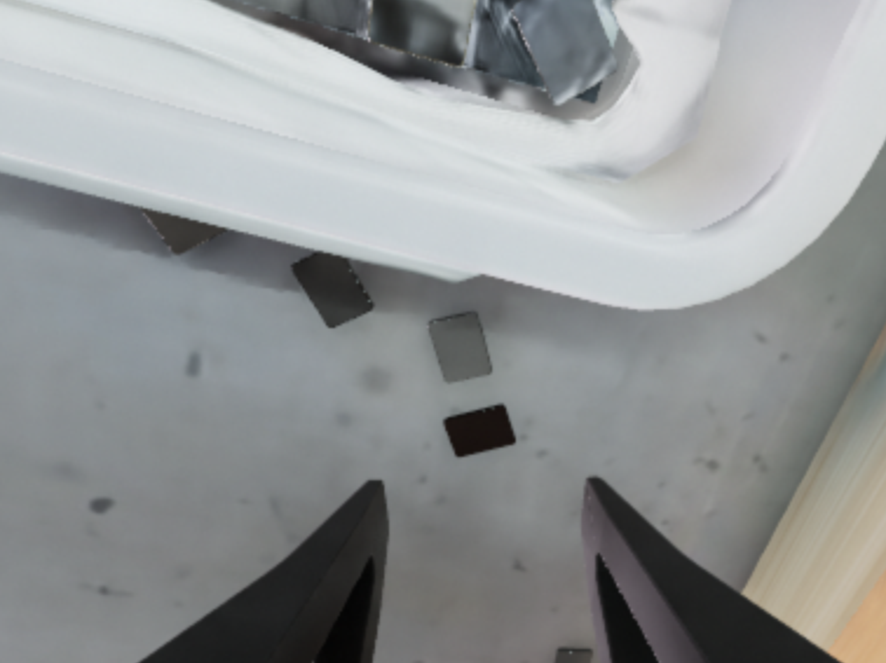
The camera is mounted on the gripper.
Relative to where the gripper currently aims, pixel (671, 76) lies 3cm to the right and 8cm up.
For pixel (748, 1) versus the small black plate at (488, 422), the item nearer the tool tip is the small black plate at (488, 422).
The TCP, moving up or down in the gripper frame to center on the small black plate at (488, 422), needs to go 1cm down.
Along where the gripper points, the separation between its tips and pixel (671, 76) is 2cm.
